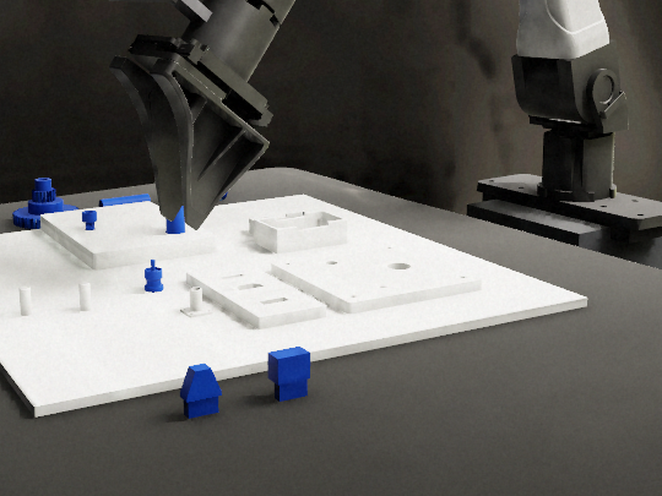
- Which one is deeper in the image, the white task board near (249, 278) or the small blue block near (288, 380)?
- the white task board
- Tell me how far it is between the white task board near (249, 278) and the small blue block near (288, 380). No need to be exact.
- 18cm
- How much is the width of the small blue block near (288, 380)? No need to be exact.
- 2cm
